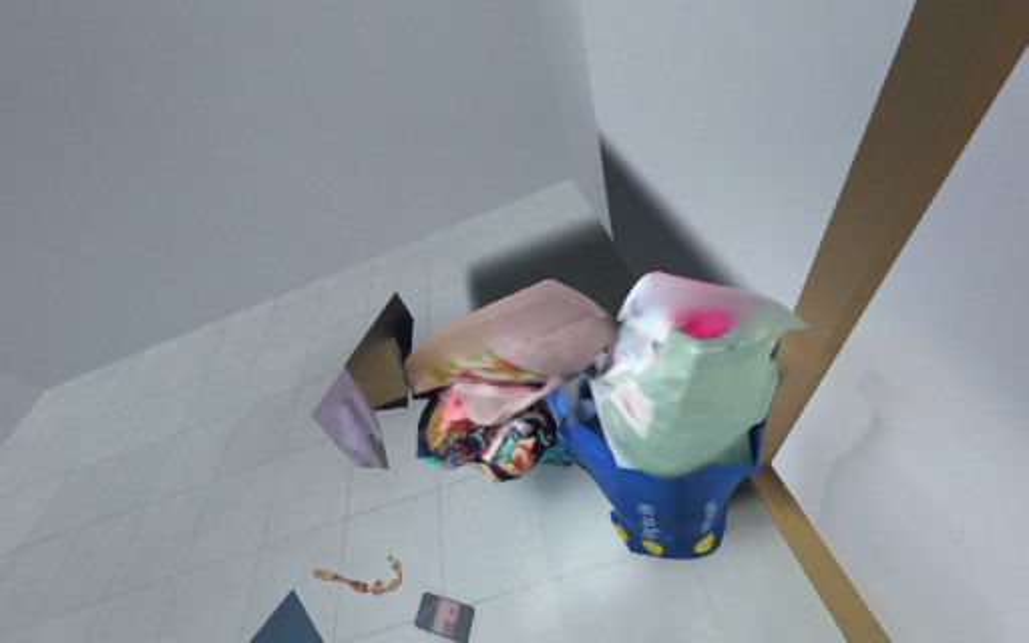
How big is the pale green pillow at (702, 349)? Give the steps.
Actual size ≈ 25.5 cm
Endpoints: (673, 439), (724, 285)
Size in pixels = √((724 - 673)² + (439 - 285)²) = 162 px
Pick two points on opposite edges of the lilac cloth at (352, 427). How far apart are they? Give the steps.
Actual size ≈ 16.9 cm
Endpoints: (333, 440), (373, 414)
Size in pixels = √((373 - 333)² + (440 - 414)²) = 48 px
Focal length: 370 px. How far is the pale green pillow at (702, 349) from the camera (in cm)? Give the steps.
Distance = focal length × actual size / size in pixels = 370 × 25.5 / 162 = 58.2 cm
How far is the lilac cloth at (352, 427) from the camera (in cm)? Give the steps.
Distance = focal length × actual size / size in pixels = 370 × 16.9 / 48 = 130.3 cm
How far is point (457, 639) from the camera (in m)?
0.895
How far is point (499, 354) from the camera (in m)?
0.739
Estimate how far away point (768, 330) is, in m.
0.558
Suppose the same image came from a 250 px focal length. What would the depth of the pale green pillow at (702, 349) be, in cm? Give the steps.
Distance = focal length × actual size / size in pixels = 250 × 25.5 / 162 = 39.4 cm
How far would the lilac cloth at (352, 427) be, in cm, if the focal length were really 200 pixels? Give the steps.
Distance = focal length × actual size / size in pixels = 200 × 16.9 / 48 = 70.4 cm
